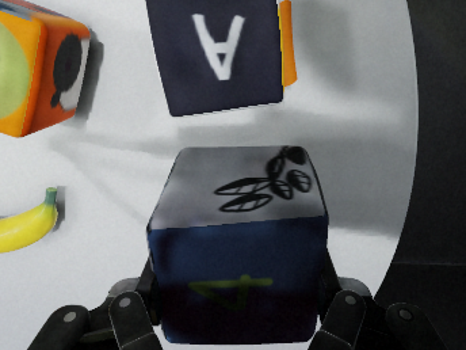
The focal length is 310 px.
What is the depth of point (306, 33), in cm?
25.0
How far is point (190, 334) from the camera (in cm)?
14.7
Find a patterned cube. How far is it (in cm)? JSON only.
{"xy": [245, 285], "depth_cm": 13.4}
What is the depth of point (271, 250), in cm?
12.6
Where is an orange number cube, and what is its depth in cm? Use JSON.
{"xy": [15, 75], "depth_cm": 18.7}
